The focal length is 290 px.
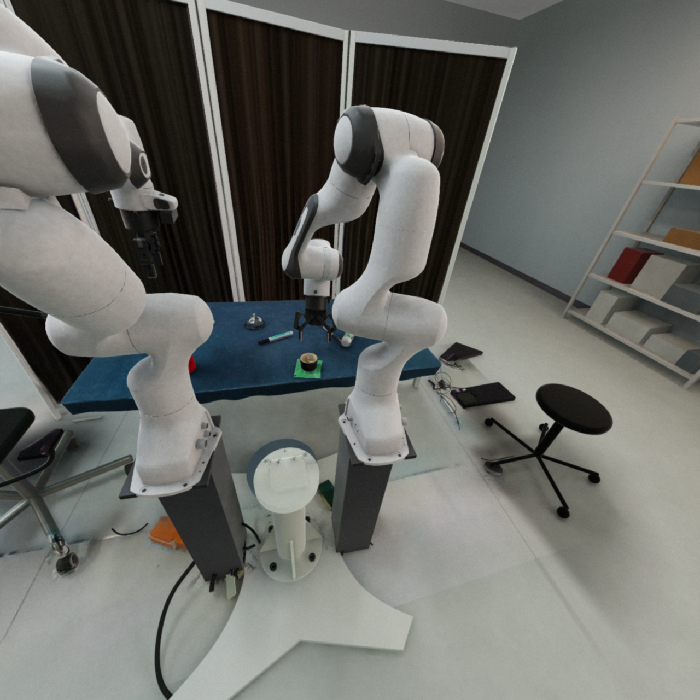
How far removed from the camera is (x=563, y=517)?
1383 mm

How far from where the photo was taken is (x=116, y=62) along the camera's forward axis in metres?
0.970

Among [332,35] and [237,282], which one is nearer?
[332,35]

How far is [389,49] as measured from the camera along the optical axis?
3.709ft

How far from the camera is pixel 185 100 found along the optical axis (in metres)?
1.062

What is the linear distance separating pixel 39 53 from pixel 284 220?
1.167 metres

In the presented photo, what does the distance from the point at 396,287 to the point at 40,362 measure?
6.188 ft

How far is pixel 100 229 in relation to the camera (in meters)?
1.217

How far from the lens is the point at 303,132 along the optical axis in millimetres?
1240

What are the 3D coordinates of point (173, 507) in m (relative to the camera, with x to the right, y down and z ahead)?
(-0.476, 0.425, 0.780)

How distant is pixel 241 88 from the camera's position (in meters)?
1.099

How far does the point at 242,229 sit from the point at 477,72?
1175 millimetres

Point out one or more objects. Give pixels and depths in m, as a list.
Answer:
- stool (589,416): 1.335 m
- black rectangular slab (470,397): 2.009 m
- dark angular slab (454,351): 2.476 m

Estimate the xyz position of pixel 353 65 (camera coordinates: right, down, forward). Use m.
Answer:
(0.012, -1.138, 1.156)

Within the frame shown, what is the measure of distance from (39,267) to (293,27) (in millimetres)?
1344

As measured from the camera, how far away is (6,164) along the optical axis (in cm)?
24.8

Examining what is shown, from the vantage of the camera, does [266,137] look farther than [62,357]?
No

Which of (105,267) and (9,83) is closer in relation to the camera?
(9,83)
